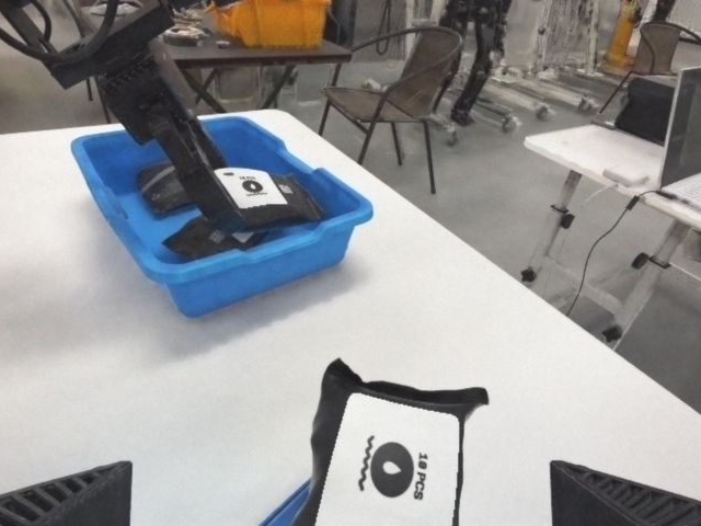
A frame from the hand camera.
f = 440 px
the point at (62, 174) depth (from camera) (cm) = 61.0
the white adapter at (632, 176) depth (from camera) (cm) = 92.8
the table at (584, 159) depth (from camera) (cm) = 102.8
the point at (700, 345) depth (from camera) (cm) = 162.3
